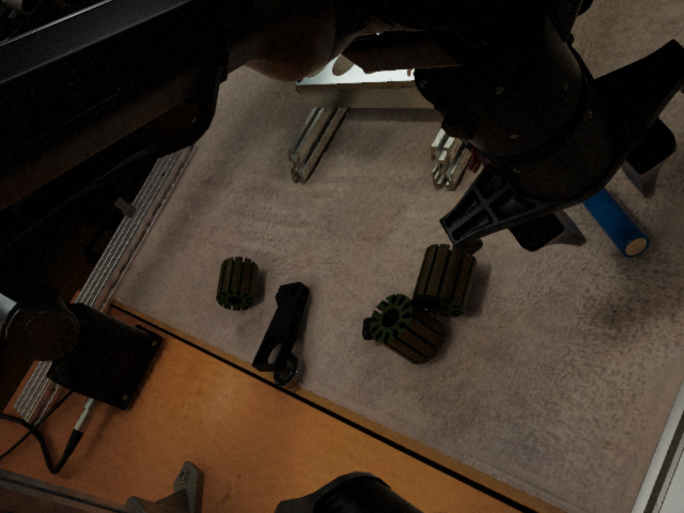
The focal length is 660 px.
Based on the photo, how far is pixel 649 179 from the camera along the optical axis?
35.9 cm

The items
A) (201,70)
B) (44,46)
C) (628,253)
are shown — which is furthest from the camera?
(628,253)

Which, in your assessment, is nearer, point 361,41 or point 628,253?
point 361,41

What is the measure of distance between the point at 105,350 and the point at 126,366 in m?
0.033

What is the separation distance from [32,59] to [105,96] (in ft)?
0.059

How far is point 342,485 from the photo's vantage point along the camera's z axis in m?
0.324

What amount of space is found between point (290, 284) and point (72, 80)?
489mm

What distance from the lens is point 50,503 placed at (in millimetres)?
471

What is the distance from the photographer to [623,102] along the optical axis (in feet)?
1.061

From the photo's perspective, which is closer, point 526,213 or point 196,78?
point 196,78

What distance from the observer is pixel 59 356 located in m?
0.716

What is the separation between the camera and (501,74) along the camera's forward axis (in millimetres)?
251

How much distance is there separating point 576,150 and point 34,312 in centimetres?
58.8

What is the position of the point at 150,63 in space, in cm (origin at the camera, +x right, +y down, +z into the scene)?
(-5.0, -5.0, 17.3)

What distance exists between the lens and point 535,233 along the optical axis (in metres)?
0.355

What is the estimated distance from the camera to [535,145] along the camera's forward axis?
282 millimetres

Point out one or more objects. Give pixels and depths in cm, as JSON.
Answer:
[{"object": "black bracket", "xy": [296, 292], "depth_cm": 64.7}, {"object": "slotted cylinder", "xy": [390, 326], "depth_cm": 49.8}, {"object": "metal ring", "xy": [296, 364], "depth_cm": 58.8}, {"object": "ribbed cylinder", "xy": [449, 284], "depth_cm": 47.9}]

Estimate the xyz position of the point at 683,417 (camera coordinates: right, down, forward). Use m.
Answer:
(0.178, 0.084, 0.343)
